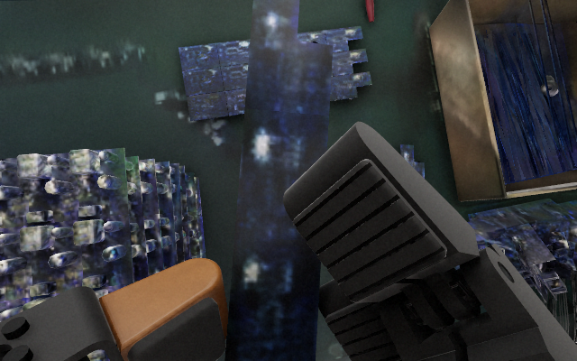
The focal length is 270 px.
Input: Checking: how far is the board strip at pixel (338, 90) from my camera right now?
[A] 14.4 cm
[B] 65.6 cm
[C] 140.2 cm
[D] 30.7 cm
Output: [D]
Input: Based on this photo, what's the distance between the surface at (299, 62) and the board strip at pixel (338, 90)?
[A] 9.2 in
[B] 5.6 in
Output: [A]
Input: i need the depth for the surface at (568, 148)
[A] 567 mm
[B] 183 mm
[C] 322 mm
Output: [C]
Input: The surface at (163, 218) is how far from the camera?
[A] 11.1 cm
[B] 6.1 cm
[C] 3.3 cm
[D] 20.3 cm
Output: [D]
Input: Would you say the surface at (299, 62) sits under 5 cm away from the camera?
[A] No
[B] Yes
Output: [A]
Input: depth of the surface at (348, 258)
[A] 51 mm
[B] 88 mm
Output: [A]
